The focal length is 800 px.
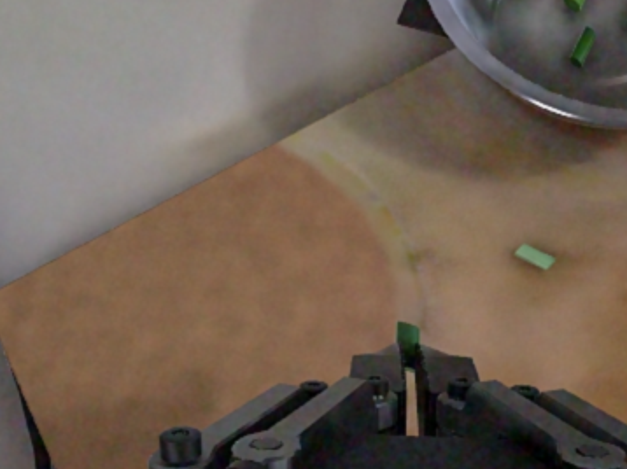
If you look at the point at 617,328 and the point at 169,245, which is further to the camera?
the point at 169,245

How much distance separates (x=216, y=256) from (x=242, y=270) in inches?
0.51

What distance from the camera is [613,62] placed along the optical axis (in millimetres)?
351

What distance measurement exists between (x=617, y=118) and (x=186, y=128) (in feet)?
0.682

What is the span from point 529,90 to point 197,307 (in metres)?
0.156

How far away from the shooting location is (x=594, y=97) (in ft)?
1.136

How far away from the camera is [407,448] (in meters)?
0.141

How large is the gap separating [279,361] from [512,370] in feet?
0.300

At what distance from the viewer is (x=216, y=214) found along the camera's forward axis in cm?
34.4

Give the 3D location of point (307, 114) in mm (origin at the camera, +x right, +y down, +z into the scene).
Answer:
(-3, -59, 396)

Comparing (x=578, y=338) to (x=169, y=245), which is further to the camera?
(x=169, y=245)

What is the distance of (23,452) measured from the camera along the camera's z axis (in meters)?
0.344

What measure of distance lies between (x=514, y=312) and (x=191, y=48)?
216 mm

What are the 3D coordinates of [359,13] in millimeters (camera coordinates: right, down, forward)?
(24, -115, 417)

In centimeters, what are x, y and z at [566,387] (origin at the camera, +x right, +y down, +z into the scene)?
(9.8, 5.9, 30.1)

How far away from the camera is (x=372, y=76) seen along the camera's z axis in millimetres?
402

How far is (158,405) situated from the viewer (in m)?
0.314

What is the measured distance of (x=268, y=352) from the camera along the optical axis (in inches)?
12.53

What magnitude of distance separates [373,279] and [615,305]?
0.098 meters

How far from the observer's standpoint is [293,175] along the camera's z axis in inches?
13.70
